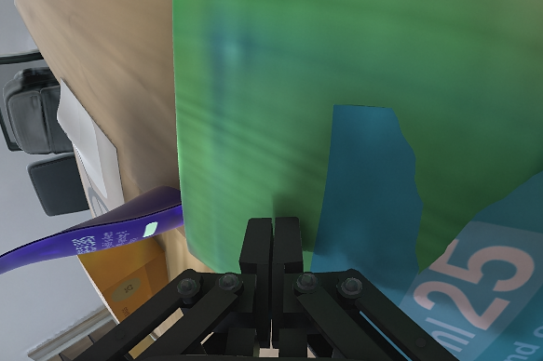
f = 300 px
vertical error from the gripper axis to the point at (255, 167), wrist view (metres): 0.019 up
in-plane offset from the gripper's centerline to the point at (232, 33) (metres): 0.012 left / 0.060 up
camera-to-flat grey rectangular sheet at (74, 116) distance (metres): 0.319
